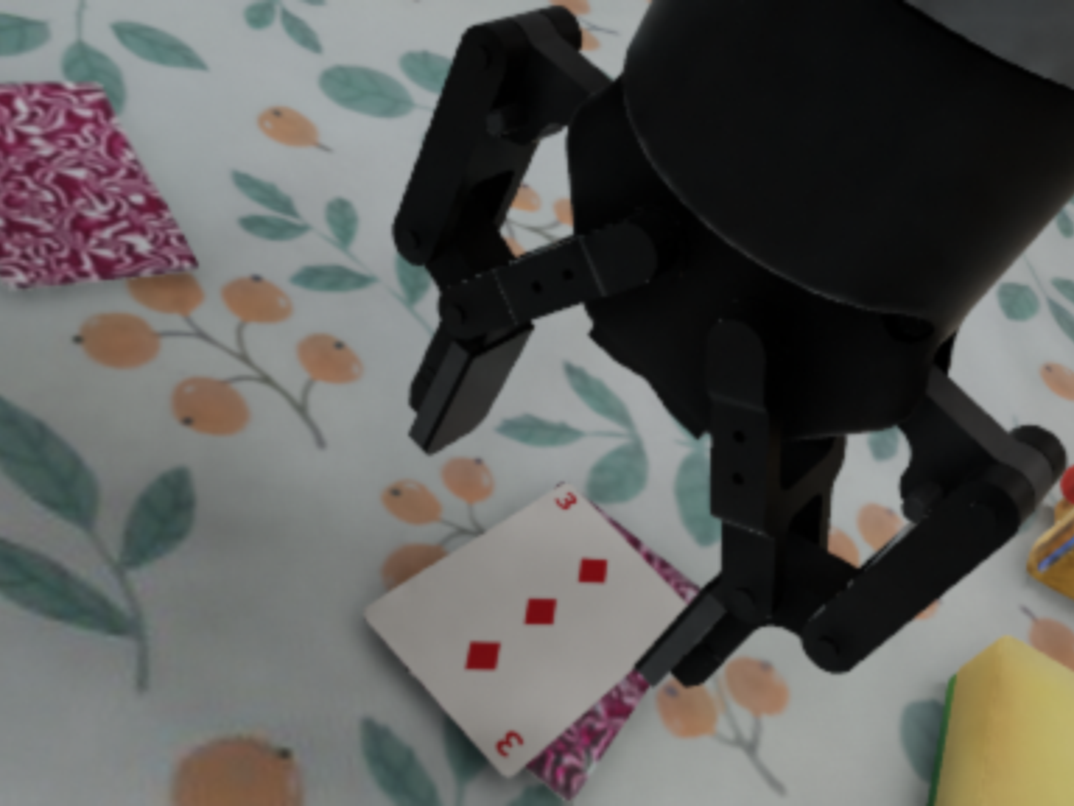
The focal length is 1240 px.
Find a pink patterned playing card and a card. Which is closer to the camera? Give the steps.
Pink patterned playing card: pixel (46, 146), depth ≈ 38.5 cm
Card: pixel (530, 636), depth ≈ 33.8 cm
Compare the depths: 33.8 < 38.5
Closer: card
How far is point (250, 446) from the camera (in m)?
0.35
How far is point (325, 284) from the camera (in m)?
0.40
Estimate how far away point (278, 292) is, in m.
0.39
